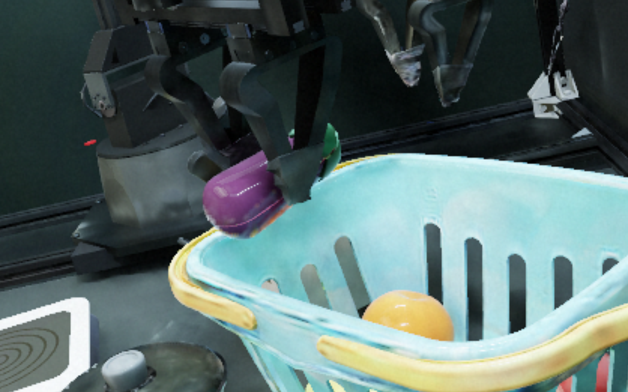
Question: which one is more distant point x=463, y=365 or point x=266, y=189
[A] point x=266, y=189 [B] point x=463, y=365
Answer: A

Question: At what distance from the camera does point x=86, y=21 appear?
[A] 1010 millimeters [B] 531 millimeters [C] 1920 millimeters
Answer: A

Question: Measure how far point x=463, y=365 and point x=86, y=21 are from each other.
[A] 498 millimeters [B] 311 millimeters [C] 194 millimeters [D] 798 millimeters
Answer: D

Question: Please tell me the depth of point x=128, y=90 as seen from the camera.
[A] 830 millimeters [B] 1667 millimeters
Answer: A

